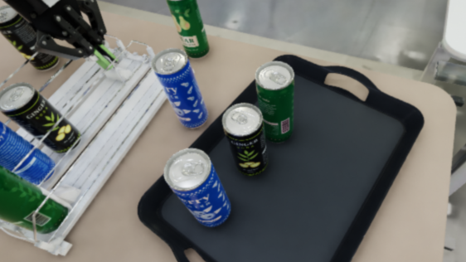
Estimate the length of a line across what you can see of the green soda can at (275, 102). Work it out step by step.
Physical span ≈ 4.9 cm
Edges: (258, 102), (293, 102)
Apparent span = 293 − 258 = 35 px
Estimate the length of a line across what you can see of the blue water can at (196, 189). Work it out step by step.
Physical span ≈ 5.0 cm
Edges: (181, 201), (217, 174)
Apparent span = √((217 − 181)² + (201 − 174)²) = 45 px
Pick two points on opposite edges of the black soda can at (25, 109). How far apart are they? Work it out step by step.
Physical span ≈ 5.3 cm
Edges: (14, 122), (40, 93)
Apparent span = √((40 − 14)² + (122 − 93)²) = 39 px
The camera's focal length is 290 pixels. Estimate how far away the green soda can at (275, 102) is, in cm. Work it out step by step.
Depth = focal length × physical span / apparent span = 290 × 4.9 / 35 = 40.6 cm
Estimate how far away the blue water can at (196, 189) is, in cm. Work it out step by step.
Depth = focal length × physical span / apparent span = 290 × 5.0 / 45 = 32.2 cm
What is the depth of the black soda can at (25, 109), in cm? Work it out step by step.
Depth = focal length × physical span / apparent span = 290 × 5.3 / 39 = 39.4 cm
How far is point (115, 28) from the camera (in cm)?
68.3
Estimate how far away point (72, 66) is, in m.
0.622
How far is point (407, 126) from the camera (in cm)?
49.0
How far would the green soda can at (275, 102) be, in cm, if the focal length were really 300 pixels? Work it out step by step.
Depth = focal length × physical span / apparent span = 300 × 4.9 / 35 = 42.0 cm
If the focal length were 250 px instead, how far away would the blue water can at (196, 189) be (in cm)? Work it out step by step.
Depth = focal length × physical span / apparent span = 250 × 5.0 / 45 = 27.8 cm
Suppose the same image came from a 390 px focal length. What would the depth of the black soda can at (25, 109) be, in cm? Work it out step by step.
Depth = focal length × physical span / apparent span = 390 × 5.3 / 39 = 53.0 cm
